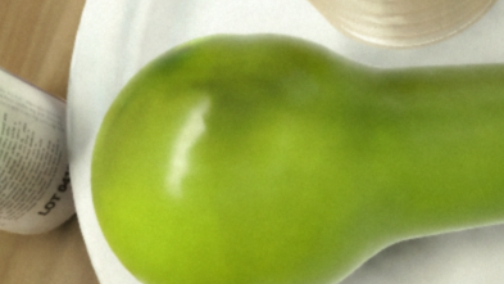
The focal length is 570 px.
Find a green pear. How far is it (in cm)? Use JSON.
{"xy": [282, 133], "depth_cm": 9.7}
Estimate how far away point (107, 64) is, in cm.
17.3
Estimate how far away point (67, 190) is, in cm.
17.3
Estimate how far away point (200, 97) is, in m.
0.101
